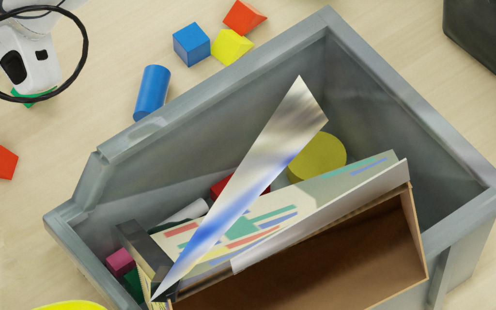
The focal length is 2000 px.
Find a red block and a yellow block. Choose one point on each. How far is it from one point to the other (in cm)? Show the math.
Red block: at (243, 22), depth ≈ 213.6 cm
Yellow block: at (228, 52), depth ≈ 212.0 cm
Difference in the image plane ≈ 3.6 cm
Depth difference = 213.6 − 212.0 = 1.6 cm
Straight-line distance = √(difference in the image plane² + depth difference²) = √(3.6² + 1.6²) = 3.9 cm
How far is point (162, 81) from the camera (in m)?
2.083
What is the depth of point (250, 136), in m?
2.001
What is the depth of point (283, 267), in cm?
185.4
